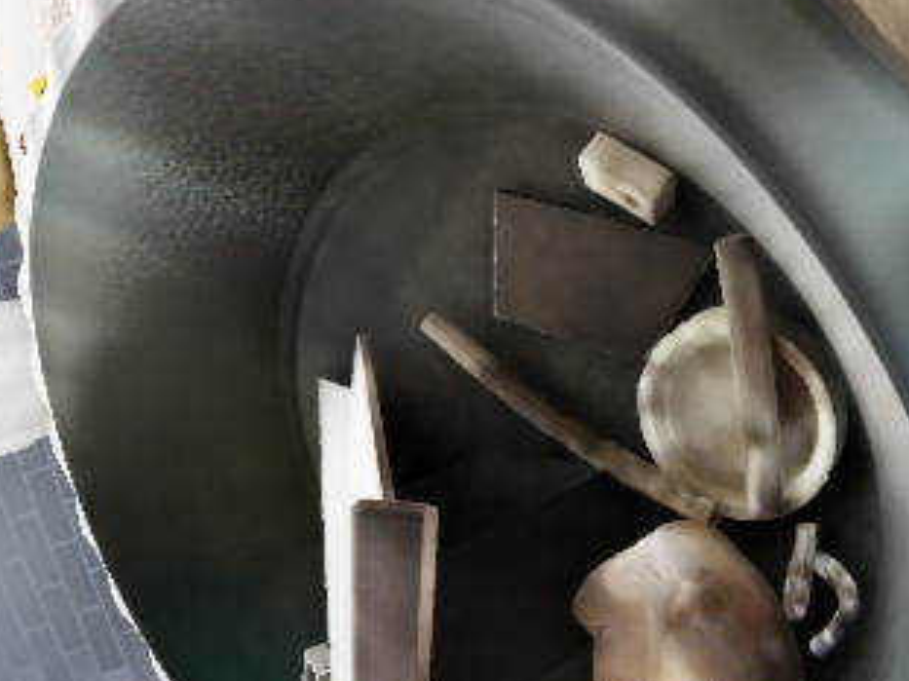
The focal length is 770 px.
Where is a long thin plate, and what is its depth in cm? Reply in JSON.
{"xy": [363, 539], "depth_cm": 8.8}
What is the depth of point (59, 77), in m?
0.172
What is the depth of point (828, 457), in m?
0.141
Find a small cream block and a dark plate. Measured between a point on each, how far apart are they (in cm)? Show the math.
Small cream block: pixel (656, 182), depth ≈ 14.6 cm
Dark plate: pixel (586, 282), depth ≈ 17.8 cm
Gap in the image plane ≈ 1.8 cm
Depth gap = 17.8 - 14.6 = 3.2 cm
Straight-line distance = √(gap in the image plane² + depth gap²) = √(1.8² + 3.2²) = 3.7 cm
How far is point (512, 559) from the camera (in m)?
0.177
